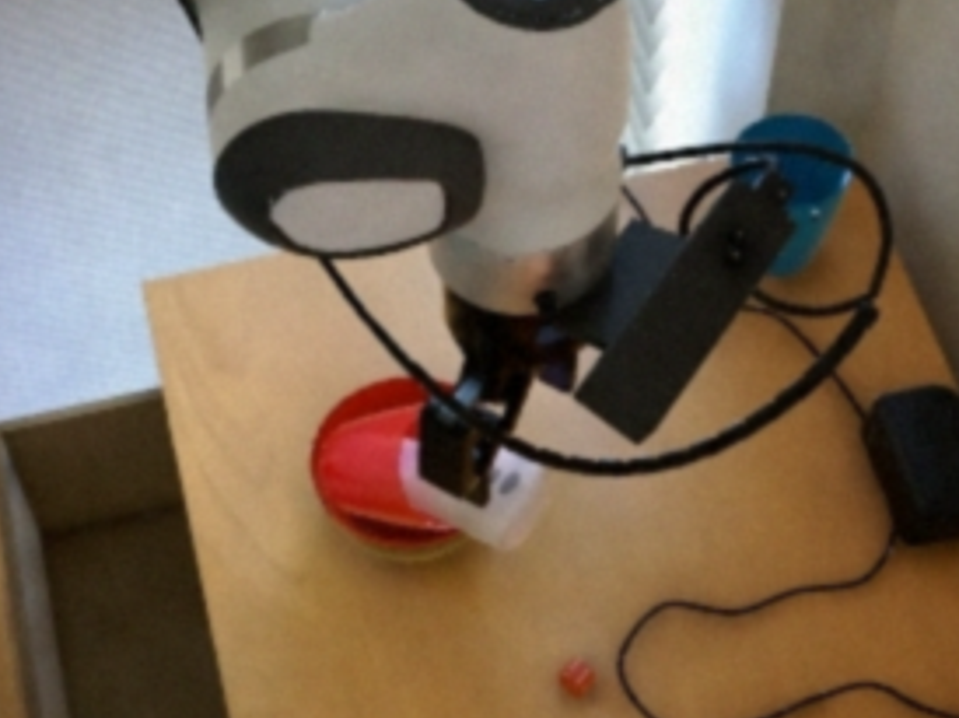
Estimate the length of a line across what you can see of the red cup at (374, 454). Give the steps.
Actual size ≈ 6.7 cm
Opposite edges: (365, 416), (392, 521)
Size in pixels = √((392 − 365)² + (521 − 416)²) = 108 px
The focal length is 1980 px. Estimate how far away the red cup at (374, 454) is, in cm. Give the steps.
Distance = focal length × actual size / size in pixels = 1980 × 6.7 / 108 = 122.8 cm
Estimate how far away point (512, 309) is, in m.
0.91
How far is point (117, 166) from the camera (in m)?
2.43
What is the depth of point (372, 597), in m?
1.21
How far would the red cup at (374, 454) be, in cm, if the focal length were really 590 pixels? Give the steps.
Distance = focal length × actual size / size in pixels = 590 × 6.7 / 108 = 36.6 cm
